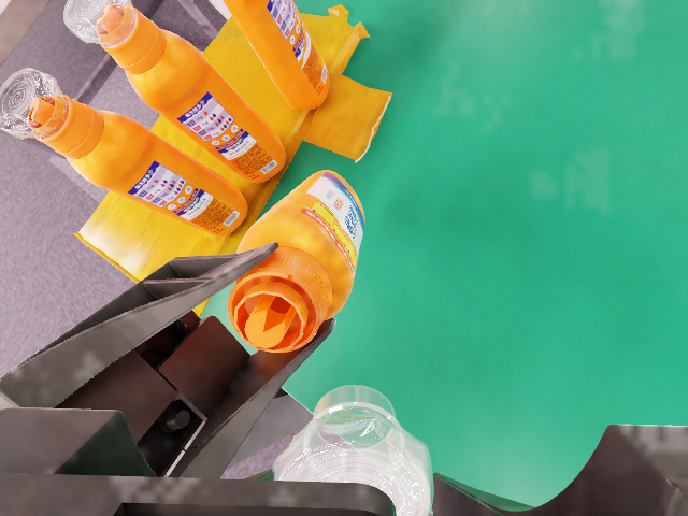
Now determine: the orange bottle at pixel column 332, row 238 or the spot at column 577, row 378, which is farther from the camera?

The spot at column 577, row 378.

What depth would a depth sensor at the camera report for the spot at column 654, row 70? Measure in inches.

Around 16.5 inches.

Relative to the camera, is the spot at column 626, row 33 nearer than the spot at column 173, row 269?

No.

